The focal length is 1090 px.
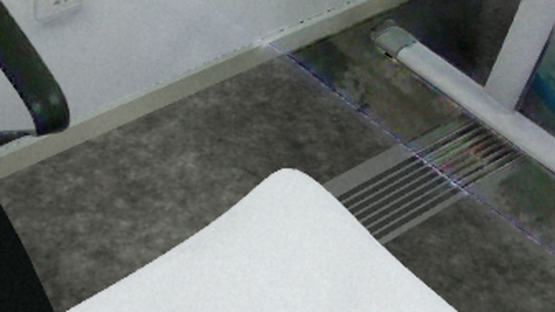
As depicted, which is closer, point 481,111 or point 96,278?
point 96,278

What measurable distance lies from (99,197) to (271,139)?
1.084 ft

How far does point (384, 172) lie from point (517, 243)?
238 mm

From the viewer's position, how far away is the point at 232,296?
2.234 ft

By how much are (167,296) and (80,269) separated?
94.5 cm

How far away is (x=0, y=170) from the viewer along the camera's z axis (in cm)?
167.1

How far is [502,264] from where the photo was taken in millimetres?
1759

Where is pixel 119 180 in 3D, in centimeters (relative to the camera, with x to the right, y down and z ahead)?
(-25.2, 4.0, 173.0)

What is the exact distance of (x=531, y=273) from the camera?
5.767 feet

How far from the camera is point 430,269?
172.2cm

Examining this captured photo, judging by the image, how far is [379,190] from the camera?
5.975 ft

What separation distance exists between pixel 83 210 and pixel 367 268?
3.331 feet

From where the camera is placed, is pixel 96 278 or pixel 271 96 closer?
pixel 96 278

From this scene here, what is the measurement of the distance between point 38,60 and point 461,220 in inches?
39.74

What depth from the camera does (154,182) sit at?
1742 millimetres

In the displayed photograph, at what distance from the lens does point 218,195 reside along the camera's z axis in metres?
1.748

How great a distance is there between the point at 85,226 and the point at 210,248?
0.975 metres

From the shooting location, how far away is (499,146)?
195.7cm

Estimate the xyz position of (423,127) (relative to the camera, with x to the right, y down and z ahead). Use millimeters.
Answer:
(254, -50, 1960)

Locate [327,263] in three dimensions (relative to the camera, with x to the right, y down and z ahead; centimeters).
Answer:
(3.2, 6.9, 71.6)
